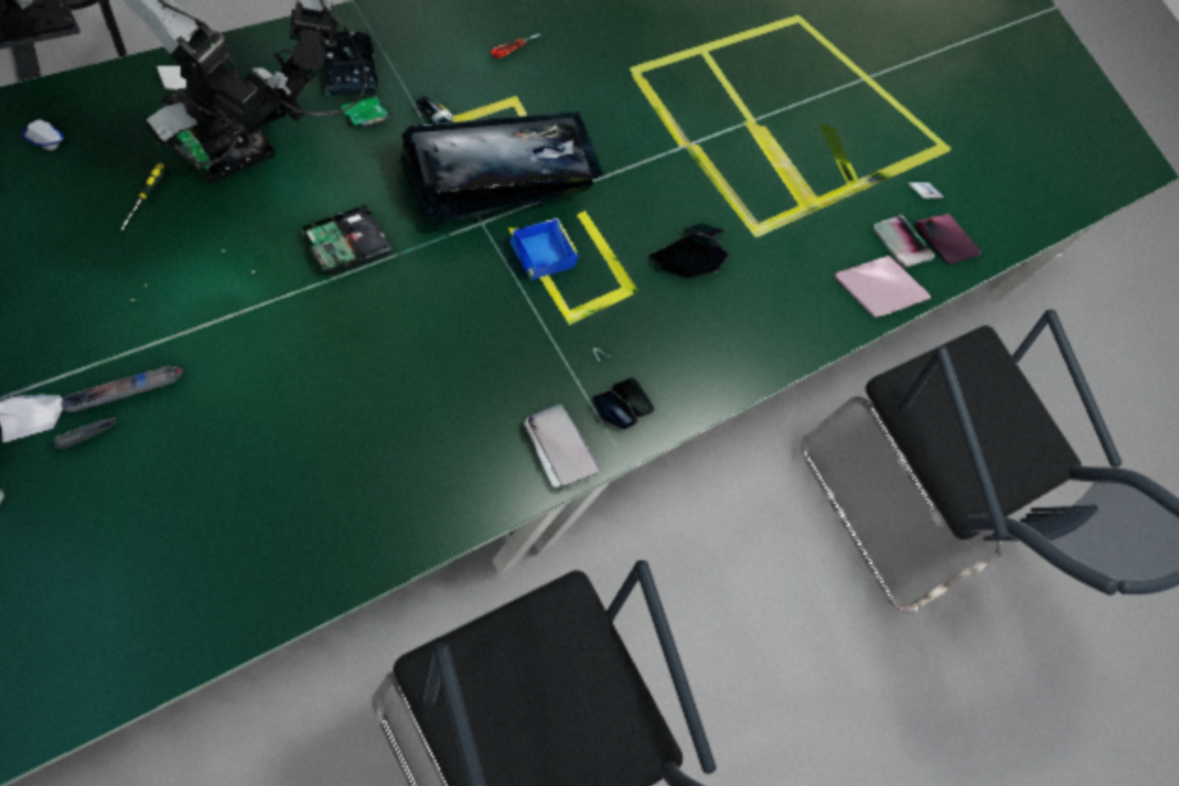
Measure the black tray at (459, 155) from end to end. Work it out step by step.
True span ~ 39.2 cm
Endpoints: (410, 159), (591, 144)
Span in the image = sqrt((591 - 410)**2 + (159 - 144)**2) = 182 px
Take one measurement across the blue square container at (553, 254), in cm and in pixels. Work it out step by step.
True span ~ 11.8 cm
Endpoints: (517, 256), (571, 240)
Span in the image = sqrt((571 - 517)**2 + (256 - 240)**2) = 56 px
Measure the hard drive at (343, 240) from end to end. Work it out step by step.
True span ~ 14.3 cm
Endpoints: (312, 252), (379, 228)
Span in the image = sqrt((379 - 312)**2 + (252 - 228)**2) = 71 px
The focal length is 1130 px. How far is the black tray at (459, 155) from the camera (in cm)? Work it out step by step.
Distance from the camera = focal length * true span / span in the image = 1130 * 39.2 / 182 = 243.4 cm
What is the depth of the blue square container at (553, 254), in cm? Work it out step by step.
Distance from the camera = focal length * true span / span in the image = 1130 * 11.8 / 56 = 238.1 cm
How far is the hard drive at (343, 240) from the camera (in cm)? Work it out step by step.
Distance from the camera = focal length * true span / span in the image = 1130 * 14.3 / 71 = 227.6 cm
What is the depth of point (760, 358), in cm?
242.4
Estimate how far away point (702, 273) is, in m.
2.441
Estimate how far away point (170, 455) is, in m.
1.962
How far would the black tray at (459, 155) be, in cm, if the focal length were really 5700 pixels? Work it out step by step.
Distance from the camera = focal length * true span / span in the image = 5700 * 39.2 / 182 = 1227.7 cm
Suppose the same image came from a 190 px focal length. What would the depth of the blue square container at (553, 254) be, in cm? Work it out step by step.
Distance from the camera = focal length * true span / span in the image = 190 * 11.8 / 56 = 40.0 cm
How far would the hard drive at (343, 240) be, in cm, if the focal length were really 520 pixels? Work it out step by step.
Distance from the camera = focal length * true span / span in the image = 520 * 14.3 / 71 = 104.7 cm
